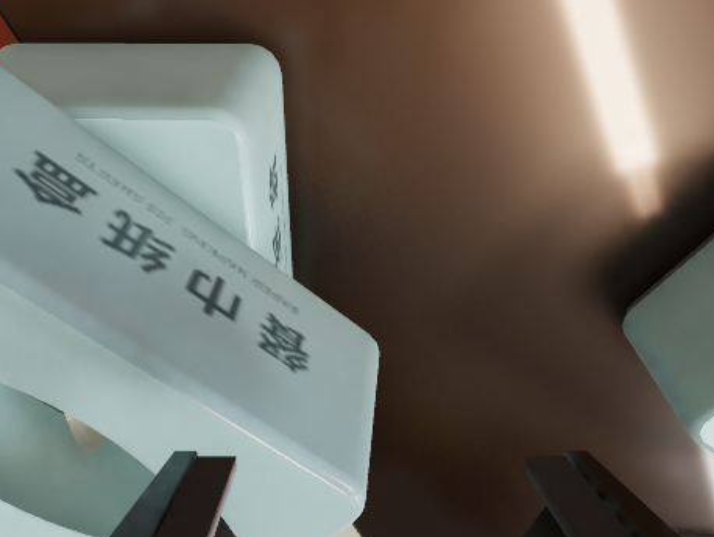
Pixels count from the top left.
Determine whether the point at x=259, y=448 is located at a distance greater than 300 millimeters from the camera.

No.

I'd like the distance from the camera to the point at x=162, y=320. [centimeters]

The point at x=162, y=320 is at a depth of 16 centimeters.

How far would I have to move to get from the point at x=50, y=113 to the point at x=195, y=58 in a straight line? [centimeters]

The segment joining the point at x=50, y=113 and the point at x=195, y=58 has a length of 6 centimeters.

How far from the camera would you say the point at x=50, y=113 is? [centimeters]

The distance between the lens and the point at x=50, y=113 is 18 centimeters.

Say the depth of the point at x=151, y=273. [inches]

In camera coordinates, the point at x=151, y=273 has a depth of 7 inches.

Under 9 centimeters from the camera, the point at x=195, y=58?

No.

